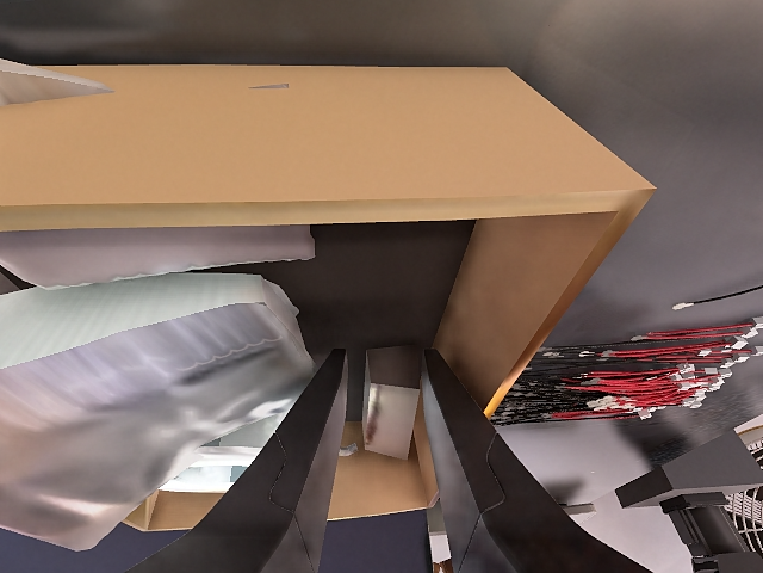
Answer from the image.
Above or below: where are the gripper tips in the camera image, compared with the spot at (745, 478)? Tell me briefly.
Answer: In the camera image, the gripper tips are above the spot at (745, 478).
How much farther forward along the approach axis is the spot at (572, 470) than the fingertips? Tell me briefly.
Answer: Something like 10.5 cm.
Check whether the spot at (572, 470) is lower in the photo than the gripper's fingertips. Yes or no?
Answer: Yes.
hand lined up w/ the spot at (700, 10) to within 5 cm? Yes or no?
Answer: No.
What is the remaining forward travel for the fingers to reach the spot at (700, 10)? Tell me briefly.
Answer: 1.2 cm along the approach axis.
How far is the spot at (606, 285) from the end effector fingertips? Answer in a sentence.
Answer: The spot at (606, 285) is 9.2 cm away.
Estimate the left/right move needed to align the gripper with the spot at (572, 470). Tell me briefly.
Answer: About 19.5 cm to the right, I think.
